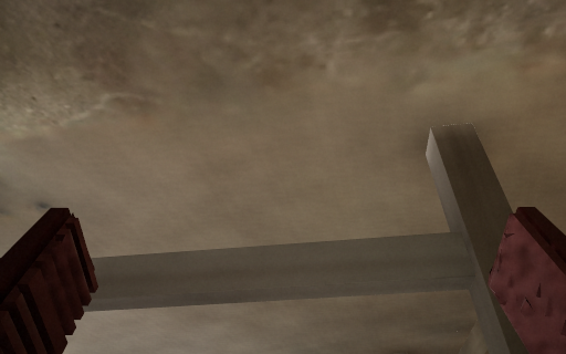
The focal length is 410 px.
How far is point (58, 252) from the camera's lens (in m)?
0.081

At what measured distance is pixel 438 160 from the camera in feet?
1.923

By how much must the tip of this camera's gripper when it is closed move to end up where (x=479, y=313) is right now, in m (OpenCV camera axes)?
(0.223, 0.140, 0.379)

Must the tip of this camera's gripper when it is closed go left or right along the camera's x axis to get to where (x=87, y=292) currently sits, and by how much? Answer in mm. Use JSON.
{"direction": "left", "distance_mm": 46}

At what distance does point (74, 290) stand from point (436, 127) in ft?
1.950

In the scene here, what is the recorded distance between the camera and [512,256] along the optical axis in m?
0.088

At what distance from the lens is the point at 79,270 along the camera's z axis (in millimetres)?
89

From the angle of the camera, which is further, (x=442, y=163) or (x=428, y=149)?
(x=428, y=149)

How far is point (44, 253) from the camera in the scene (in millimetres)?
80

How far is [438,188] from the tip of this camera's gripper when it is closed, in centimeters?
55.0

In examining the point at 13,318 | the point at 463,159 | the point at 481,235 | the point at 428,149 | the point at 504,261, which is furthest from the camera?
the point at 428,149

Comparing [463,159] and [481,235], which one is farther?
[463,159]

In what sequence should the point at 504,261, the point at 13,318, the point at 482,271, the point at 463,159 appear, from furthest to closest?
the point at 463,159 → the point at 482,271 → the point at 504,261 → the point at 13,318

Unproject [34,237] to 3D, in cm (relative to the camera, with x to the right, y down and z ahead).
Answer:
(-4.9, 1.2, 8.1)

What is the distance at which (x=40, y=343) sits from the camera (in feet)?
0.246

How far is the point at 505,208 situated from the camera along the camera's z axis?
503mm

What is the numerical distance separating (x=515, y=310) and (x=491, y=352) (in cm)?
43.1

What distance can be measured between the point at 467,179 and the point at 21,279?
1.796 ft

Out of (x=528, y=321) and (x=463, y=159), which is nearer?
(x=528, y=321)

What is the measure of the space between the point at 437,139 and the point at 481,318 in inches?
9.69

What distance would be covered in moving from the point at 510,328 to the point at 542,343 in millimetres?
397

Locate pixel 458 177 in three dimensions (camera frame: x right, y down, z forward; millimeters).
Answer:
(230, 1, 543)

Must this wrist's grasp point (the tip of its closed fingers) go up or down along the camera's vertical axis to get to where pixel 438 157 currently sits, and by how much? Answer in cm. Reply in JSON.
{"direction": "up", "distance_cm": 4.4}

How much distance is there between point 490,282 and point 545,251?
23 mm

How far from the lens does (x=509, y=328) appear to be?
41.3 centimetres

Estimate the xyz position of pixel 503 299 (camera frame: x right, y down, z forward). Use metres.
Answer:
(0.049, 0.027, 0.092)

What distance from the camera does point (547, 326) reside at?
0.077 m
